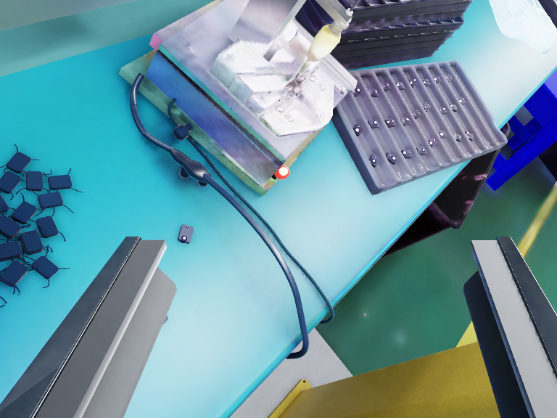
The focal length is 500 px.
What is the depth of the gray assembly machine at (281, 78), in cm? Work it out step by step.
Actual size ≈ 19.0 cm
Endpoints: (193, 11), (331, 117)
Size in the image = √((331 − 193)² + (117 − 11)²) = 174 px
Depth = focal length × actual size / size in the image = 500 × 19.0 / 174 = 54.6 cm
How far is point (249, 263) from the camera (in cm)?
54.2
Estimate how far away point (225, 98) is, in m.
0.518
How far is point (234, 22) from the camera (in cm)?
57.1
